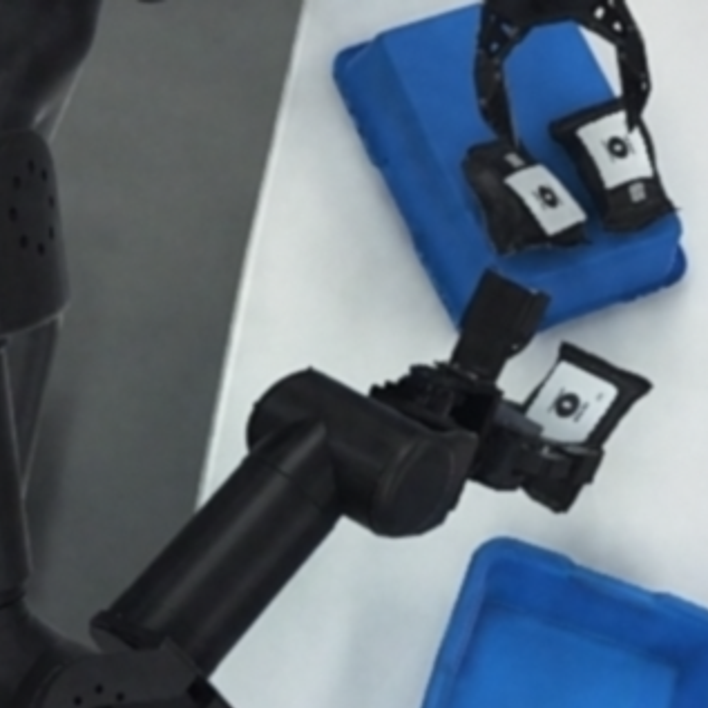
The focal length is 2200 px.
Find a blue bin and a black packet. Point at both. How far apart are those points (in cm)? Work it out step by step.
Blue bin: pixel (539, 624), depth ≈ 186.3 cm
Black packet: pixel (566, 400), depth ≈ 173.2 cm
Difference across the image ≈ 19.0 cm
Depth difference = 186.3 − 173.2 = 13.1 cm
Distance = √(difference across the image² + depth difference²) = √(19.0² + 13.1²) = 23.1 cm
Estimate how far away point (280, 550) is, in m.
1.38
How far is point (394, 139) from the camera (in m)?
1.96
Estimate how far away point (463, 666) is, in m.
1.83
